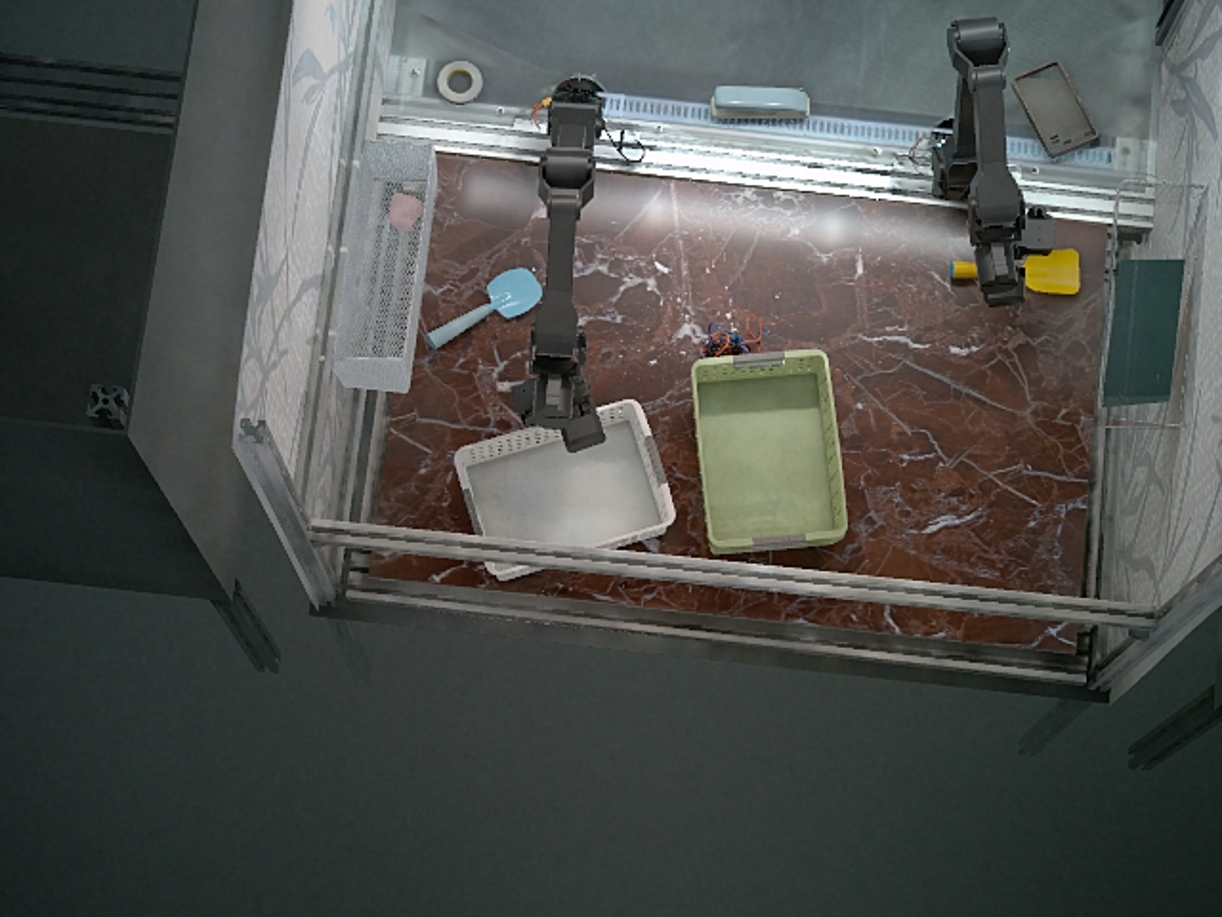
Find the real distance, not the image one, between the brown rectangular tray at <1054, 109> and the clear basket at <1154, 234>. [meters] ~0.45 metres
What's the distance from my viewpoint to the light blue stapler in meters? ~4.15 metres
What does the green basket at <787, 449> measure across in meters? ~0.22 metres
The white mesh basket at <356, 367> — depth in meters? ~3.75 metres
